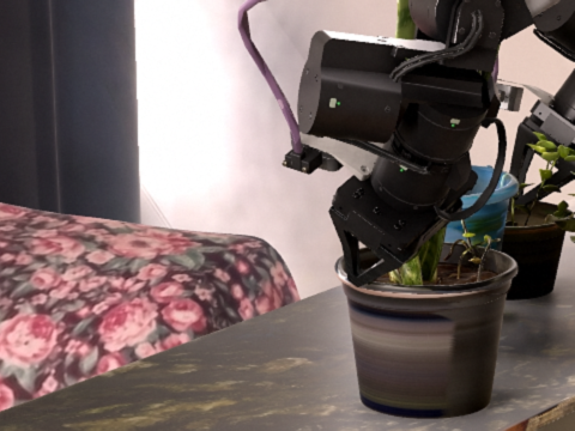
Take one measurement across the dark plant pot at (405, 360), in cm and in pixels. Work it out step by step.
Physical span ≈ 11.9 cm
Edges: (352, 340), (504, 309)
Apparent span = √((504 − 352)² + (340 − 309)²) = 155 px
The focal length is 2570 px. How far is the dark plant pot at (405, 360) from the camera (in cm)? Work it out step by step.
Distance = focal length × physical span ÷ apparent span = 2570 × 11.9 ÷ 155 = 197.3 cm
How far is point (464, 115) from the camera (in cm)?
176.9
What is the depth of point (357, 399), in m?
2.013
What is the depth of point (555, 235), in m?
2.290
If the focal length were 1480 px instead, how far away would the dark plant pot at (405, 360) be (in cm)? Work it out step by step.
Distance = focal length × physical span ÷ apparent span = 1480 × 11.9 ÷ 155 = 113.6 cm
